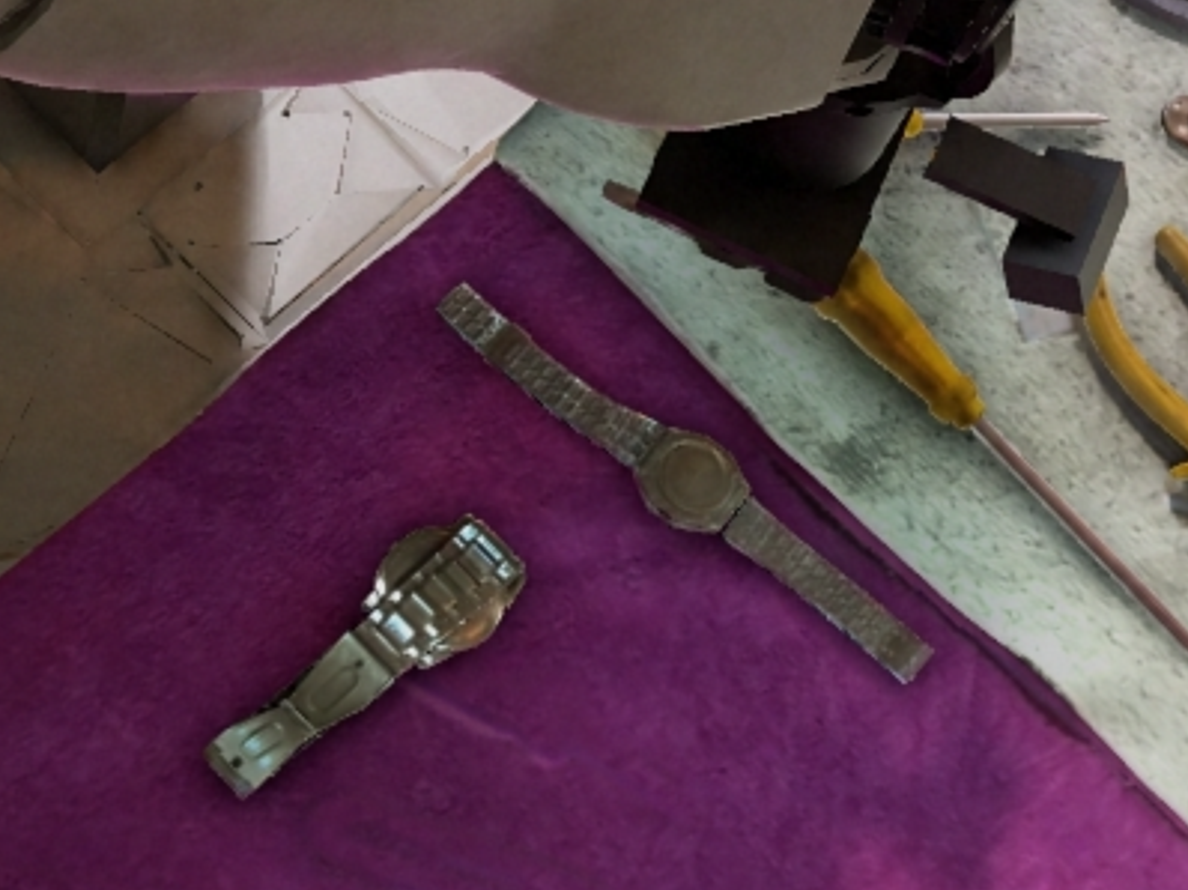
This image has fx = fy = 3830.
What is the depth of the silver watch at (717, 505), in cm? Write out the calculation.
Physical size ≈ 20.0 cm
Edge pixels: (456, 287), (917, 671)
Apparent size = √((917 - 456)² + (671 - 287)²) = 600 px
Depth = focal length · physical size / apparent size = 3830 · 20.0 / 600 = 127.7 cm
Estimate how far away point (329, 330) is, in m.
1.284
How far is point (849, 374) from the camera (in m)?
1.302
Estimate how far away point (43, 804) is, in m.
1.213
